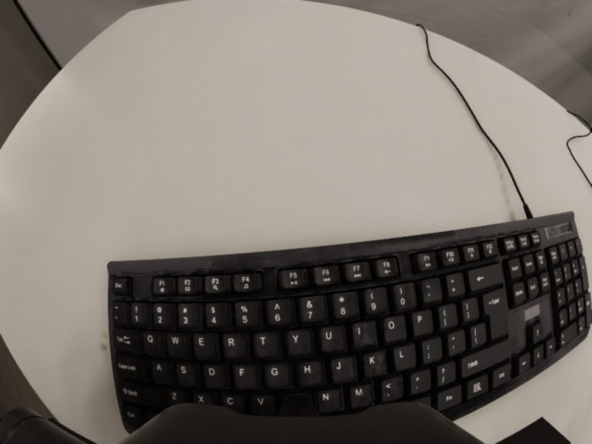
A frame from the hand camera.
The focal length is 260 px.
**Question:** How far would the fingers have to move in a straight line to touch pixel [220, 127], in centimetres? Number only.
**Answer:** 23.0

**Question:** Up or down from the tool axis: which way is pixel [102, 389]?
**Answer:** down

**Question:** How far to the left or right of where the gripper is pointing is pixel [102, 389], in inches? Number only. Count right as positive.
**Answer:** -6.4

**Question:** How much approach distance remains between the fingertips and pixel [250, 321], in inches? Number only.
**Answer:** 1.0

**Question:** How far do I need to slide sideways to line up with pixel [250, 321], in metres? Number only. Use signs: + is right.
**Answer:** -0.027

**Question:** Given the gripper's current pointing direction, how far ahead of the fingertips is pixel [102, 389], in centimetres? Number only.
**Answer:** 2.2

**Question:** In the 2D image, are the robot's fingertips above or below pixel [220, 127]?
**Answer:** below

